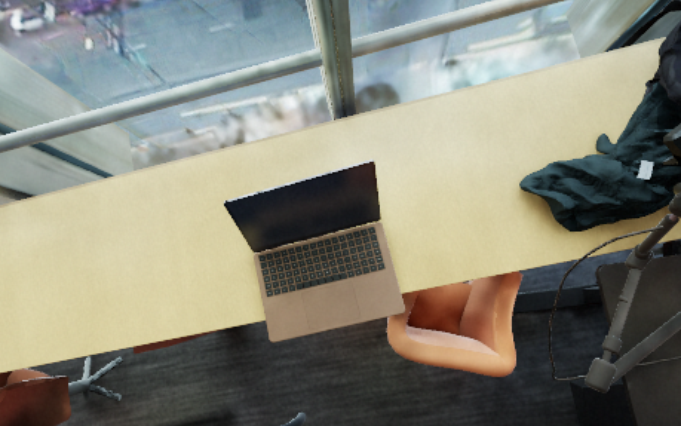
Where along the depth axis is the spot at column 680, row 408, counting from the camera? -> About 98.9 cm
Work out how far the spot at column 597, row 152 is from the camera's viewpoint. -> About 109.9 cm
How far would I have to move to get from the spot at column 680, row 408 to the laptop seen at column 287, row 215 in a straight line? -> About 90.2 cm
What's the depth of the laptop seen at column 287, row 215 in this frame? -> About 100.3 cm
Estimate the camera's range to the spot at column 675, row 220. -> About 73.1 cm
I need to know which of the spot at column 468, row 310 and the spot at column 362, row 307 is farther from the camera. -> The spot at column 468, row 310
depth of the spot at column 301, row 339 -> About 178.8 cm
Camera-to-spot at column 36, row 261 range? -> About 112.7 cm
